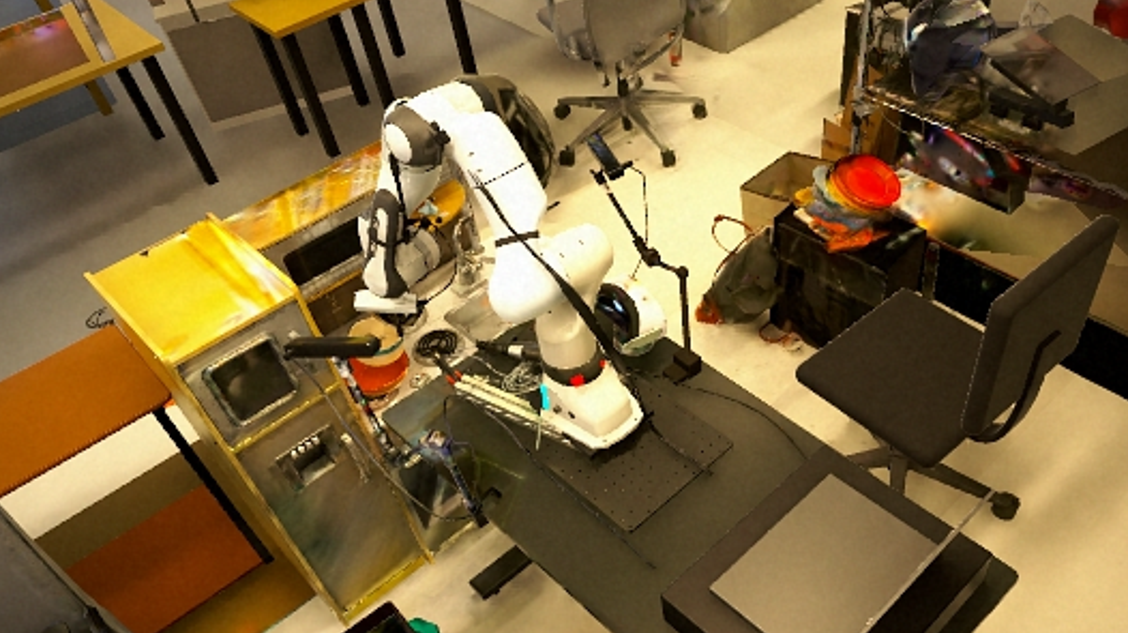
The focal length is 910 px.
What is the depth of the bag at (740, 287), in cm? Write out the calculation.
True size ≈ 33.1 cm
Opposite edges: (731, 325), (755, 229)
Size in the image = √((755 − 731)² + (325 − 229)²) = 99 px
Depth = focal length × true size ÷ size in the image = 910 × 33.1 ÷ 99 = 304.3 cm
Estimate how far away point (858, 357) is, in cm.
233.8
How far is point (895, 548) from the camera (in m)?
1.571
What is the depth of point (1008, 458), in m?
2.688
